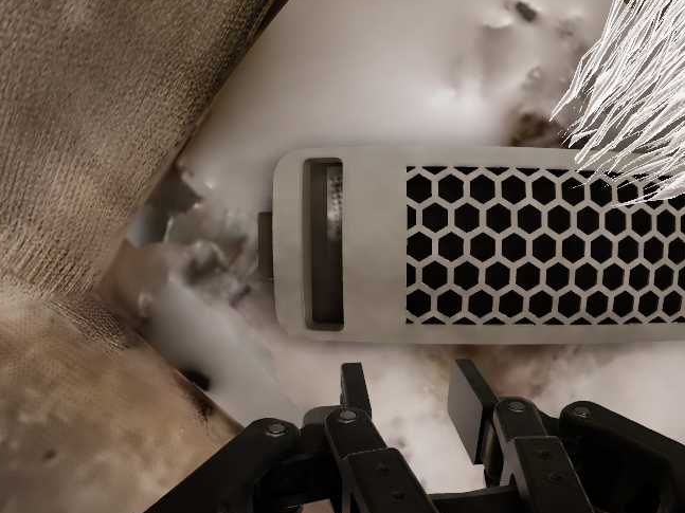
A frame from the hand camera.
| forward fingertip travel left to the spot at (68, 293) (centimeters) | 9.6 |
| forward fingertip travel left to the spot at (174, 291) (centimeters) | 10.6 |
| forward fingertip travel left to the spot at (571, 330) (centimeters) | 4.2 |
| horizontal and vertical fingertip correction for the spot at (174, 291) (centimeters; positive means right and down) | -11.5, -0.7 |
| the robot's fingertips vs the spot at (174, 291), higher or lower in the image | lower |
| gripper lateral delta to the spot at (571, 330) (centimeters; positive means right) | 9.1 |
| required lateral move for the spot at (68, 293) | left |
